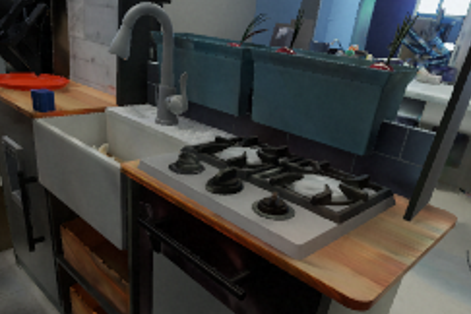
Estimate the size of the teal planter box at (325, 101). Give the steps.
True size ≈ 23.1 cm
Opposite edges: (253, 90), (397, 113)
Apparent size = sqrt((397 - 253)^2 + (113 - 90)^2) = 146 px
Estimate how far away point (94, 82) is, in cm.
103.2
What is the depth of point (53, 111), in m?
0.787
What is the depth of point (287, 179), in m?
0.495
